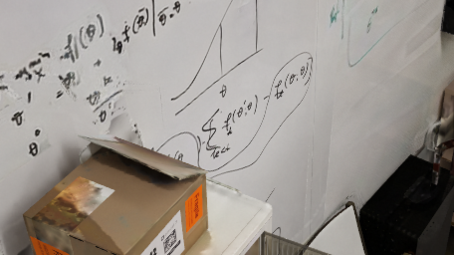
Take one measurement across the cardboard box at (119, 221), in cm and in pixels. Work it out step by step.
Actual span ≈ 27.8 cm
Edges: (48, 192), (189, 250)
Span in pixels = sqrt((189 - 48)^2 + (250 - 192)^2) = 152 px
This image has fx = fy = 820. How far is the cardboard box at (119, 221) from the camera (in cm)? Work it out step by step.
Distance from the camera = focal length * actual span / span in pixels = 820 * 27.8 / 152 = 150.0 cm
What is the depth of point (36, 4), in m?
1.356
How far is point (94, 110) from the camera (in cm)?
158.3
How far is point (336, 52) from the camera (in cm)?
239.3
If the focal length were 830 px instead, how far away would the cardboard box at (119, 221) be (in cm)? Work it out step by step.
Distance from the camera = focal length * actual span / span in pixels = 830 * 27.8 / 152 = 151.8 cm
